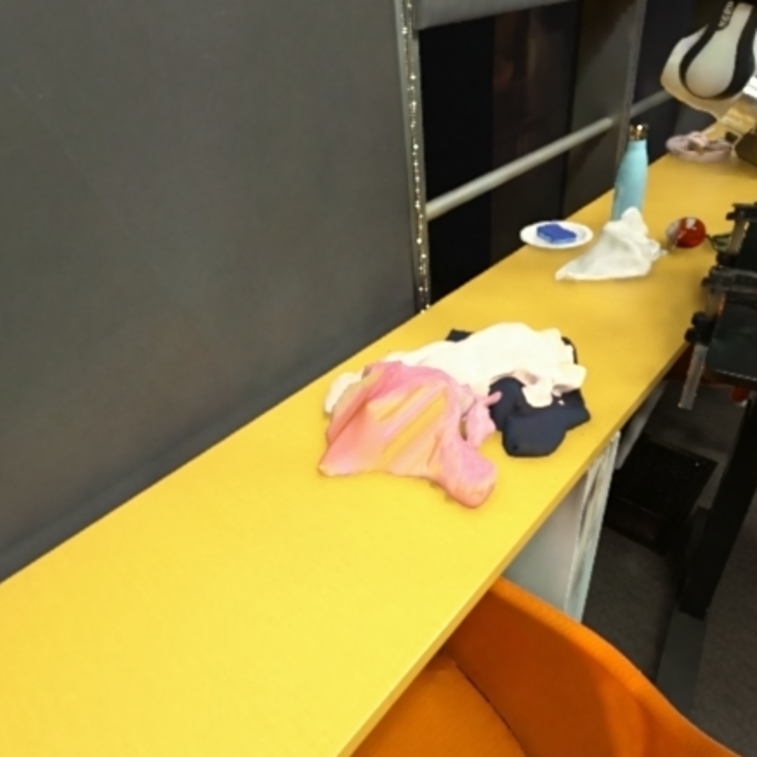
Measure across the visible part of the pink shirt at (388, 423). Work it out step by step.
Real size ≈ 23.6 cm
Endpoints: (331, 411), (480, 444)
Apparent size = sqrt((480 - 331)^2 + (444 - 411)^2) = 153 px
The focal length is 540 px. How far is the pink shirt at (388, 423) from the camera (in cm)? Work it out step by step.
Distance from the camera = focal length * real size / apparent size = 540 * 23.6 / 153 = 83.3 cm
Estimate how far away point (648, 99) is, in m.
1.860
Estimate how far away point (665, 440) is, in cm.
176.6
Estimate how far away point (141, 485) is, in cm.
84.9
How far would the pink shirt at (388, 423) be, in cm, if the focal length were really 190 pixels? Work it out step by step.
Distance from the camera = focal length * real size / apparent size = 190 * 23.6 / 153 = 29.3 cm
